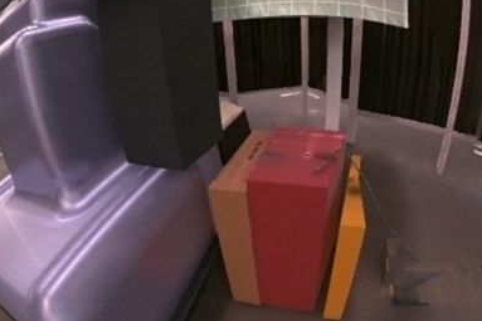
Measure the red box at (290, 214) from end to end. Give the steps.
Real size ≈ 43.0 cm
Edges: (280, 307), (300, 128)
Size in the image = √((300 - 280)² + (307 - 128)²) = 180 px
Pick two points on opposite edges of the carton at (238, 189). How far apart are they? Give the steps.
Real size ≈ 43.8 cm
Edges: (230, 287), (245, 109)
Size in the image = √((245 - 230)² + (287 - 109)²) = 179 px
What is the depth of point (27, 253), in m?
0.28
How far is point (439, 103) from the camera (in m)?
1.04
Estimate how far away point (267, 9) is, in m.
0.48
